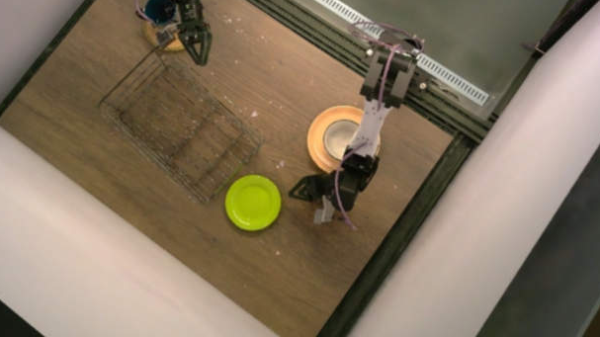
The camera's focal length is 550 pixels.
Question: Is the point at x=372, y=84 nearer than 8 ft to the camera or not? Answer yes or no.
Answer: yes

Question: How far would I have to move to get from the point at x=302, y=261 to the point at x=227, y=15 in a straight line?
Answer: about 2.5 ft

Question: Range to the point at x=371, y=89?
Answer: about 3.8 ft

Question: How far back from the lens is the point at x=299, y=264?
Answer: about 4.8 ft

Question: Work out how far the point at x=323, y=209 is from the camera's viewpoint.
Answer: about 4.6 ft

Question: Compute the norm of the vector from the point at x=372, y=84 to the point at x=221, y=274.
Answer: about 2.2 ft

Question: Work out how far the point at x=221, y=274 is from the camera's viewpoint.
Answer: about 4.9 ft

